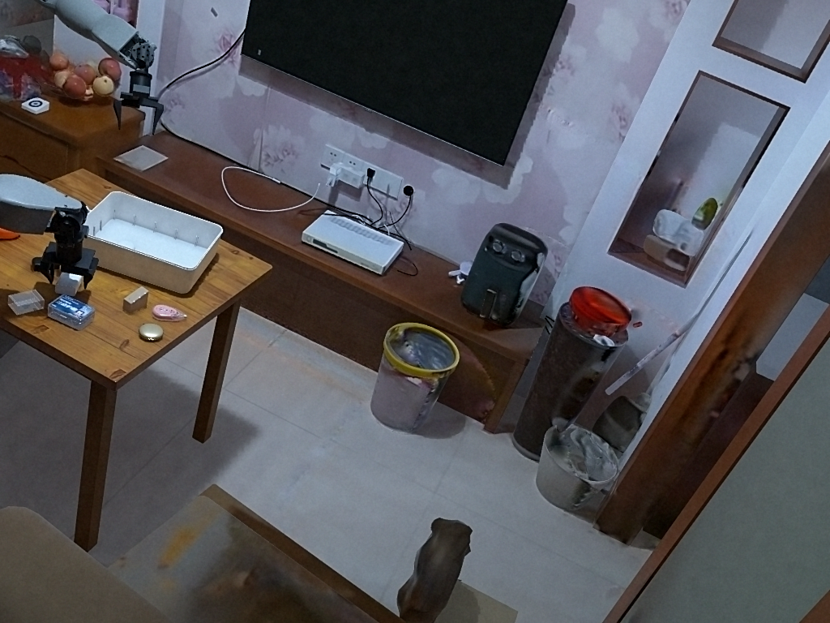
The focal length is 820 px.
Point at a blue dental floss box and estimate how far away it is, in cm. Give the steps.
Location: (62, 311)
Edge pixels: (50, 302), (91, 321)
Span in pixels = √((91 - 50)² + (321 - 302)²) = 45 px
Physical span ≈ 9.9 cm
Distance from the camera = focal length × physical span / span in pixels = 820 × 9.9 / 45 = 180.4 cm
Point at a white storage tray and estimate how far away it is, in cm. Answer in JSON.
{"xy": [176, 261], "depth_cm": 220.3}
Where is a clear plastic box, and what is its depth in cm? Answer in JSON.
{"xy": [19, 306], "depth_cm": 185.0}
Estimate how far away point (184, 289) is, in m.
2.091
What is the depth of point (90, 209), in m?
2.286
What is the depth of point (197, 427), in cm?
260.5
